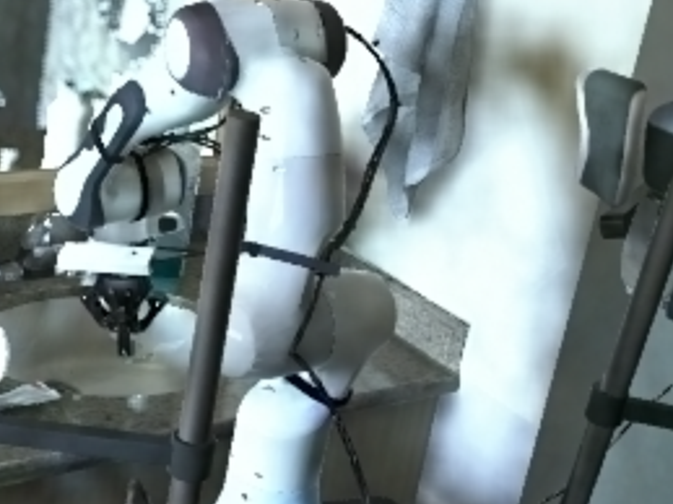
Q: The spot at 53,66 is how far from the camera? Tell me briefly.
A: 248 centimeters from the camera.
Q: does the grey hanging towel at 435,113 exceed 400 centimeters in distance from the camera
A: no
Q: What's the z-distance of the spot at 546,297 from the camera? Tell me briefly.
A: About 231 centimeters from the camera.
Q: camera to the spot at 526,229 distance pls
Tell me briefly.
A: Roughly 233 centimeters from the viewpoint.
Q: hey which is further back, the spot at 276,435 or the spot at 16,89
Tell me briefly.
A: Farther: the spot at 16,89
Q: Which is nearer in depth, the spot at 144,76 or the spot at 479,380? Answer in a sentence.
A: The spot at 144,76 sits closer.
Q: How far are the grey hanging towel at 435,113 and the spot at 53,66 from each other? Tell me briefly.
A: Straight line: 59 centimeters.
Q: Can you estimate how far the spot at 16,89 is from the spot at 479,380? Tell me briefly.
A: Just about 82 centimeters.
